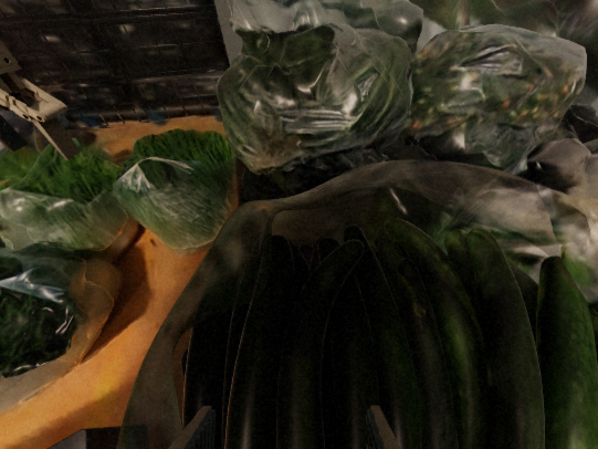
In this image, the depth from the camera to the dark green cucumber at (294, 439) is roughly 18.4 centimetres.
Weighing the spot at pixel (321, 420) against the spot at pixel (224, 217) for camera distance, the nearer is the spot at pixel (321, 420).
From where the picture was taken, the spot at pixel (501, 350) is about 20.2 centimetres away.
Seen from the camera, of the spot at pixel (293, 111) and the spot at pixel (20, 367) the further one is the spot at pixel (20, 367).
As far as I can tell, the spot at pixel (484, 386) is 22.1 centimetres from the camera.
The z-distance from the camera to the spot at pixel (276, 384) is 21.8 centimetres.
